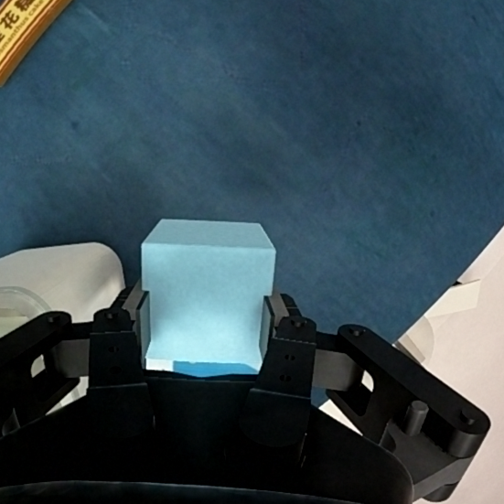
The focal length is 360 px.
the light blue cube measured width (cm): 4.9
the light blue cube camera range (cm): 13.2
